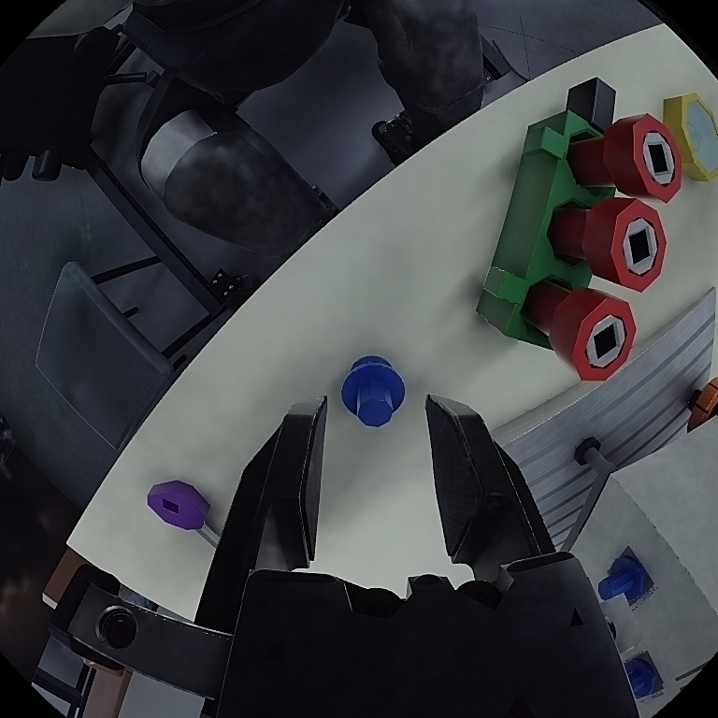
[request] Camera distance of the blue flanged cylinder at [375, 403]?
[reply] The camera sees the blue flanged cylinder at [375, 403] at a depth of 101mm.
[request] How far is the key at [167, 502] from where the picture was taken?
[reply] Seen from the camera, the key at [167, 502] lies at a depth of 160mm.
[request] Does the red octagonal cylinder at [584, 342] fall at a range of less than 41mm from the camera? Reply YES or NO.
[reply] NO
